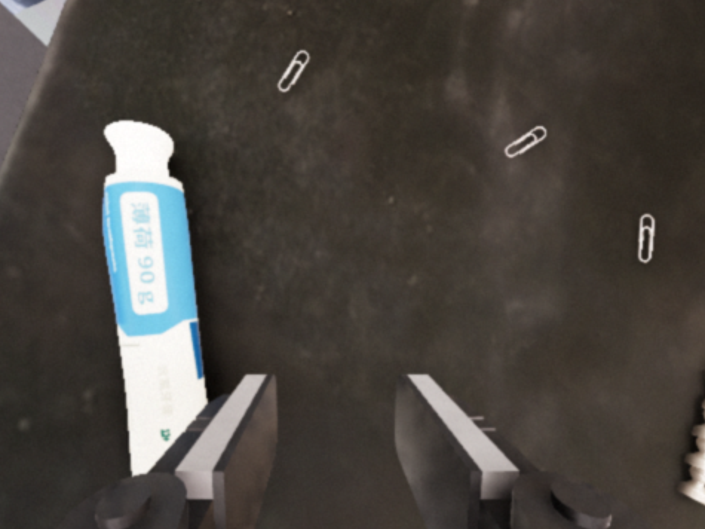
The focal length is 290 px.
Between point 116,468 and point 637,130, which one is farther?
point 637,130

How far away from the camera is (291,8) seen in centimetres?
18.3

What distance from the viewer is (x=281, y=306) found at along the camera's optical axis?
155 mm

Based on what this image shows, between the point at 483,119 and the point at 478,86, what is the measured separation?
0.76 inches

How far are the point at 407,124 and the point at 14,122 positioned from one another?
0.29 m

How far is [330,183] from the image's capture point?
169 mm

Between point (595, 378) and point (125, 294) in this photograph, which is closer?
point (125, 294)

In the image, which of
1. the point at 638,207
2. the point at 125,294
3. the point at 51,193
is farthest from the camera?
the point at 638,207

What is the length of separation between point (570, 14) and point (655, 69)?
58mm

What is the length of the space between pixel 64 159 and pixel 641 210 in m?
0.32

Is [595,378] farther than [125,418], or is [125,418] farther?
[595,378]

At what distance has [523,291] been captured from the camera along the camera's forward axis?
172mm

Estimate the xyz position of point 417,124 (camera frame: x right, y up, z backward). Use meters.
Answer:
(0.033, 0.076, -0.180)

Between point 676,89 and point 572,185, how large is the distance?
0.274ft

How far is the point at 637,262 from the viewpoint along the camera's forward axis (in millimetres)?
182

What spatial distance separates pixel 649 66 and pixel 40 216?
35.4 centimetres

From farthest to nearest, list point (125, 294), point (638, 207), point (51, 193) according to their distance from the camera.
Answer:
point (638, 207), point (51, 193), point (125, 294)

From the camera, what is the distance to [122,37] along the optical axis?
6.64 inches

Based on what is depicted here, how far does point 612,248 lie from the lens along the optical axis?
0.18 m

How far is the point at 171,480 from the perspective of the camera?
0.101 feet

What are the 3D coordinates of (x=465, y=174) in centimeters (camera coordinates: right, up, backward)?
(6.0, 4.7, -17.9)

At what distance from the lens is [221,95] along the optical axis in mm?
170

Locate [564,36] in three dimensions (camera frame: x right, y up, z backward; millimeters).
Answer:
(117, 127, -199)
